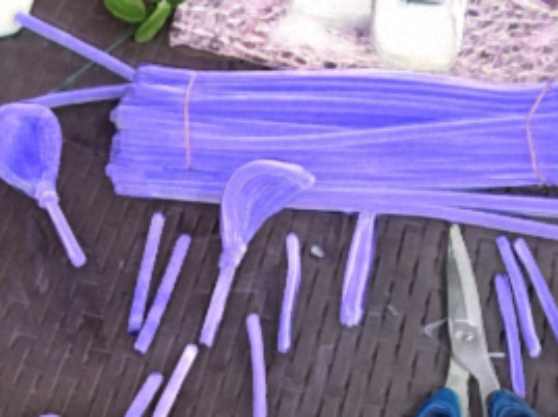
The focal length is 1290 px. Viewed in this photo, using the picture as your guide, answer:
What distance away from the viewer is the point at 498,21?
0.764m

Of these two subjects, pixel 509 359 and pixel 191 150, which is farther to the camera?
pixel 191 150

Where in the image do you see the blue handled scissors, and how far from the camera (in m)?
(457, 380), 0.634 m

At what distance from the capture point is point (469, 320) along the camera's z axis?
656 mm

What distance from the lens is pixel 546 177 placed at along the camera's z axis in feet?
2.306

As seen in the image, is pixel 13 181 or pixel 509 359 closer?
pixel 509 359

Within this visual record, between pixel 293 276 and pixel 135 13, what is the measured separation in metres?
0.221

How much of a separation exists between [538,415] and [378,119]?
0.188 metres

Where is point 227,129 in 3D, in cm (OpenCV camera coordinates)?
(-2.9, -4.3, 71.1)

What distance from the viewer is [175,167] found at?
2.357 feet

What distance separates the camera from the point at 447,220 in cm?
70.3

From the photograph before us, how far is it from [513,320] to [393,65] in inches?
7.55

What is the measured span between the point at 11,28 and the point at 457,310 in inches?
13.05

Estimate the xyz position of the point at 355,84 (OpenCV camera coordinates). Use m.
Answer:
(0.042, -0.068, 0.717)

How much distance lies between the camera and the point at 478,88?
711mm

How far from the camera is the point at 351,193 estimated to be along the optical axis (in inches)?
27.83

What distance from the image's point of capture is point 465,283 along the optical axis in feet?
2.201

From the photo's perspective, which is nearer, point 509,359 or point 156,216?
point 509,359
